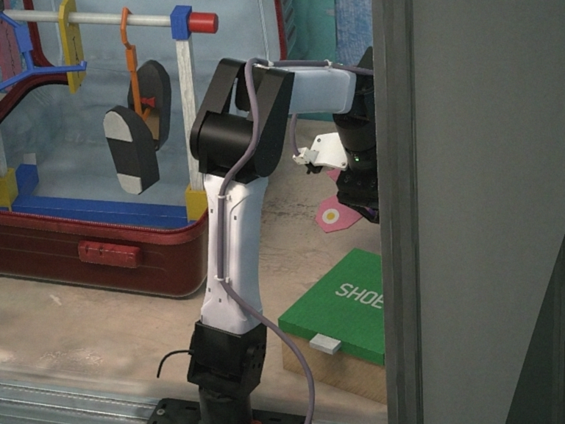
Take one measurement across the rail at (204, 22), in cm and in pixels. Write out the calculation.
Actual span ~ 4.1 cm
Opposite edges: (187, 22), (218, 23)
Apparent span = sqrt((218 - 187)**2 + (23 - 22)**2) = 31 px
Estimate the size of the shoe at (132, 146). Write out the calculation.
Actual span ~ 12.6 cm
Opposite edges: (120, 105), (145, 190)
Apparent span = sqrt((145 - 120)**2 + (190 - 105)**2) = 89 px
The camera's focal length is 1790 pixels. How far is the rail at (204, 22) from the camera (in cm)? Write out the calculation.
Depth = focal length * actual span / apparent span = 1790 * 4.1 / 31 = 236.7 cm
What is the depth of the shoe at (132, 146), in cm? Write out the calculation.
Depth = focal length * actual span / apparent span = 1790 * 12.6 / 89 = 253.4 cm
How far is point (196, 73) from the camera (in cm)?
274.3
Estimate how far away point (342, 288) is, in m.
2.32
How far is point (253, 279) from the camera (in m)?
2.13
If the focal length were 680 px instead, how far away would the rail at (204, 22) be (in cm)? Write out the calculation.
Depth = focal length * actual span / apparent span = 680 * 4.1 / 31 = 89.9 cm
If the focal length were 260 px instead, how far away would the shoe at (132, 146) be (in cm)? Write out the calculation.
Depth = focal length * actual span / apparent span = 260 * 12.6 / 89 = 36.8 cm
